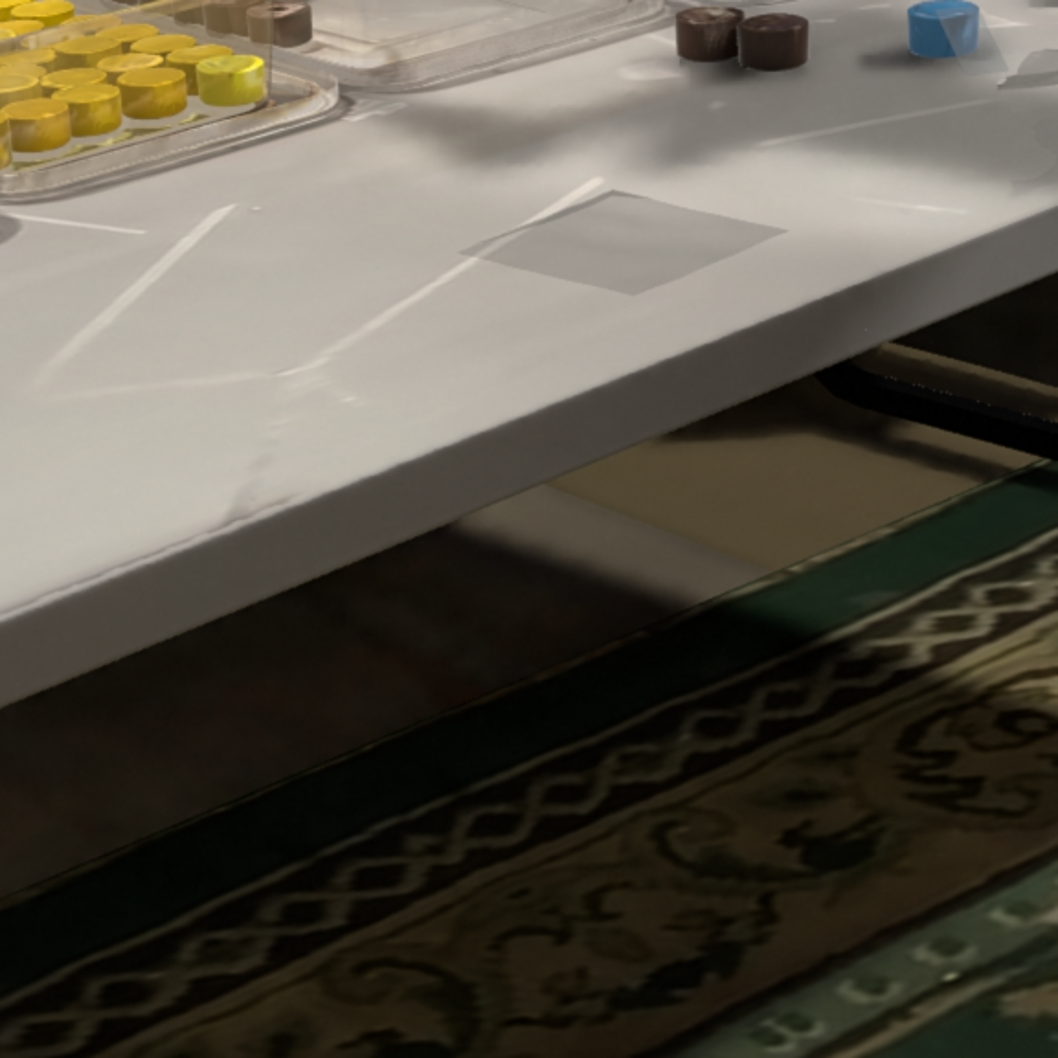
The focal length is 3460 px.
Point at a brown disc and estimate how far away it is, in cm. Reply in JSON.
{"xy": [765, 48], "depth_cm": 94.4}
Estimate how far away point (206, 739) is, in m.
1.352
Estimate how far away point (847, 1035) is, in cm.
111.0
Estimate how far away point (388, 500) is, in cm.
70.4
